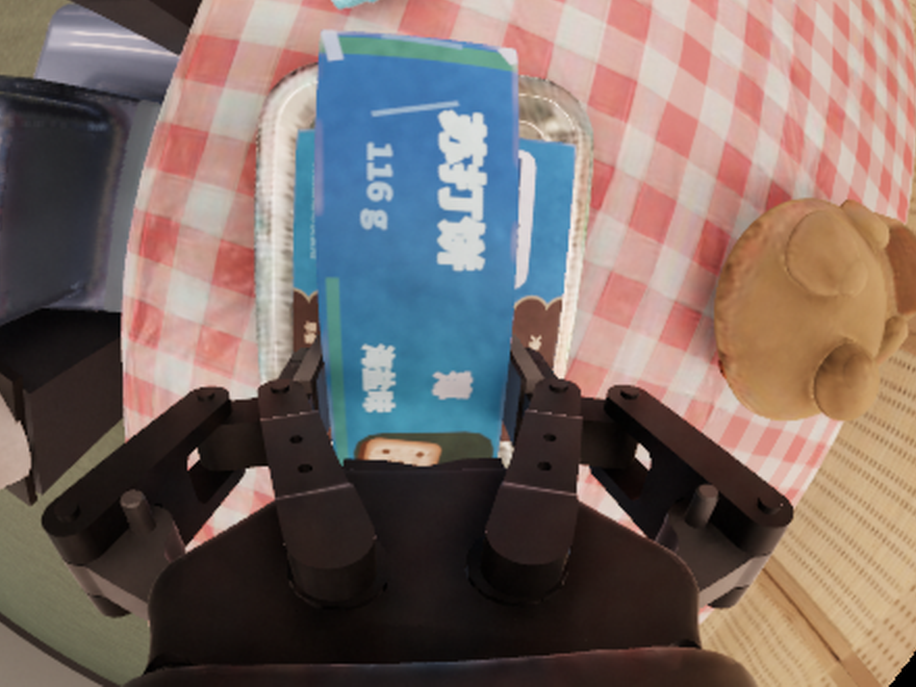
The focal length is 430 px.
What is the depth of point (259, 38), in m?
0.22
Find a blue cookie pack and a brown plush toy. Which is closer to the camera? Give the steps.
Blue cookie pack: at (392, 298), depth ≈ 11.7 cm
Brown plush toy: at (835, 313), depth ≈ 15.2 cm
Comparison: 11.7 < 15.2
Closer to the camera: blue cookie pack
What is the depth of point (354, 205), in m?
0.11
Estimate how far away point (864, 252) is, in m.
0.15
